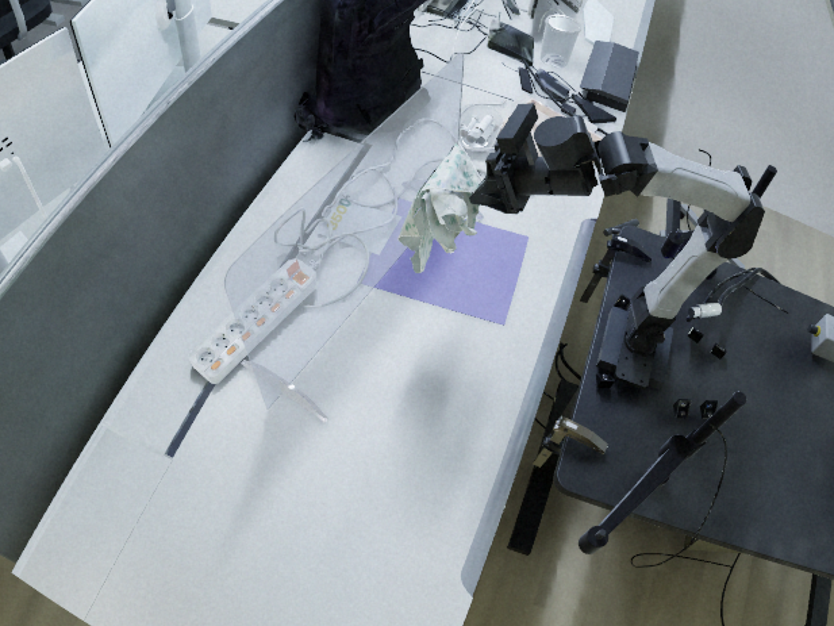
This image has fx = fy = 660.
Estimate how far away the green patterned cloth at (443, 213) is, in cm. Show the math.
Actual size ~ 10.9 cm
Endpoints: (417, 193), (470, 235)
Apparent size = sqrt((470 - 417)**2 + (235 - 193)**2) = 68 px
Distance from the camera = focal length * actual size / apparent size = 660 * 10.9 / 68 = 105.8 cm
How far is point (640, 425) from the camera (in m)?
1.25
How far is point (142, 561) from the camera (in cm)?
101.6
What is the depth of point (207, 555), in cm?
104.0
